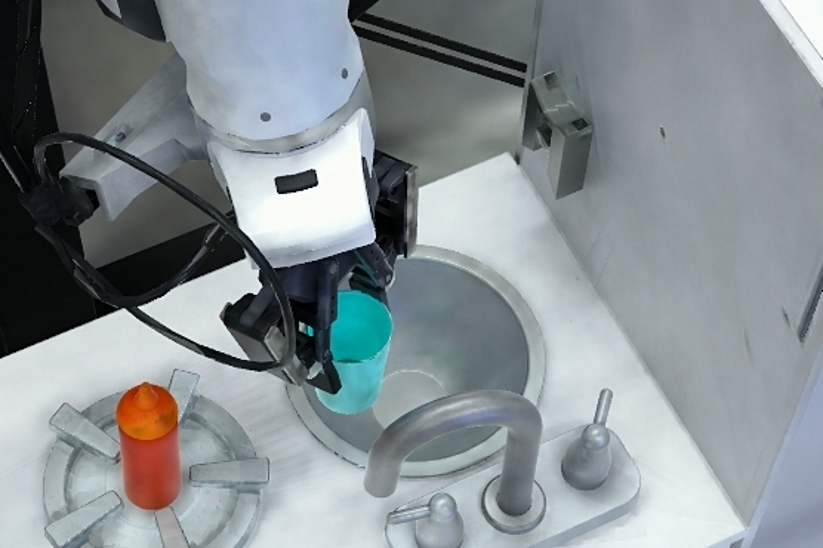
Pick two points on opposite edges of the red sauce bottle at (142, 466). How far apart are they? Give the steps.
Physical span ≈ 3.4 cm
Opposite edges: (121, 468), (180, 464)
Apparent span = √((180 - 121)² + (468 - 464)²) = 59 px
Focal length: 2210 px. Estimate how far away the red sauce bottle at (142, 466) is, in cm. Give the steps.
Depth = focal length · physical span / apparent span = 2210 · 3.4 / 59 = 127.4 cm
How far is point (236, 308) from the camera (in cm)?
115.9
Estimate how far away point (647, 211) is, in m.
1.273
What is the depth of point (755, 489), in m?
1.290
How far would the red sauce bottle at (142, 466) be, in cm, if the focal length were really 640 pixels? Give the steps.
Depth = focal length · physical span / apparent span = 640 · 3.4 / 59 = 36.9 cm
